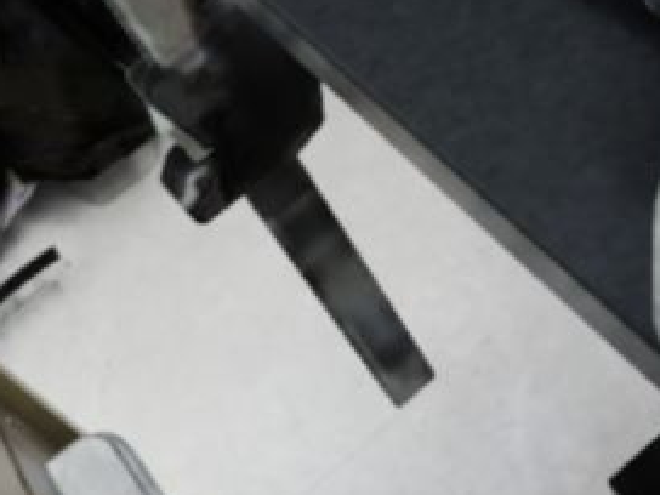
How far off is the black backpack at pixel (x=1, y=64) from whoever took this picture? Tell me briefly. Depth: 49.0 inches.
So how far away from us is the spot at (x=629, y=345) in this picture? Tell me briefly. Approximately 6.8 inches.
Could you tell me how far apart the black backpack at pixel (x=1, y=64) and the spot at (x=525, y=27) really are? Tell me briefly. approx 43.5 inches
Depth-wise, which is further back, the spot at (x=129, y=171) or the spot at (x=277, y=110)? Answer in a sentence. The spot at (x=129, y=171) is farther.
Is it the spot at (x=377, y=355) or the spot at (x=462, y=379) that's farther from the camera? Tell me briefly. Looks like the spot at (x=462, y=379).
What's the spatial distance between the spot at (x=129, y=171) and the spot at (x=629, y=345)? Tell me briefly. Somewhere around 47.5 inches.
